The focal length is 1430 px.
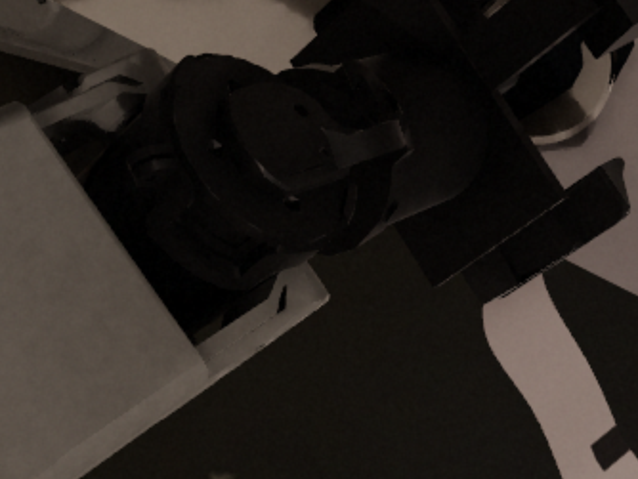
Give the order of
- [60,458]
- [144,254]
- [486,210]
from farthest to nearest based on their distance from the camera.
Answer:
[486,210] > [144,254] > [60,458]

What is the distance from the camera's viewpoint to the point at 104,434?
347 millimetres

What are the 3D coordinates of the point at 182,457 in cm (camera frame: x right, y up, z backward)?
(-15.1, -24.0, -158.7)

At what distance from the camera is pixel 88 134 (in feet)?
1.37

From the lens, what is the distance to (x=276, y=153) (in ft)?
1.29

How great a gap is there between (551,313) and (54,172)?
283 mm

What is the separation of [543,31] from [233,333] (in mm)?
150

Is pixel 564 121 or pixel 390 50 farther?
pixel 564 121

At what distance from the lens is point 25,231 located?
14.05 inches

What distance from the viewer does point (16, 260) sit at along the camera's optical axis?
35.2 centimetres

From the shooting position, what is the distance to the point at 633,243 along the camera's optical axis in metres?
0.61

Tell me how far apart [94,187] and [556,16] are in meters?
0.16

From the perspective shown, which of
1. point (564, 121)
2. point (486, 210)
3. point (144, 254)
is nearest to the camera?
point (144, 254)

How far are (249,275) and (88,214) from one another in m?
0.05

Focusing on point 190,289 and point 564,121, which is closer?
point 190,289

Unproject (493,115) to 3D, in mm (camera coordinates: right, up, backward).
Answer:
(60, 43, -494)

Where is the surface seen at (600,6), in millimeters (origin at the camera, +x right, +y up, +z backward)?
(88, 73, -447)

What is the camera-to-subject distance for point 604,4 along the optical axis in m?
0.45

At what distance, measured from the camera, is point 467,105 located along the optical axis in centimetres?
48.8

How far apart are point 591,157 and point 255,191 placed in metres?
0.26

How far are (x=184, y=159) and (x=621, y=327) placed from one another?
46.66 inches

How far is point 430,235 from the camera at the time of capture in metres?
0.52

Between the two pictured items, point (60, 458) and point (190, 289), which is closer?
point (60, 458)
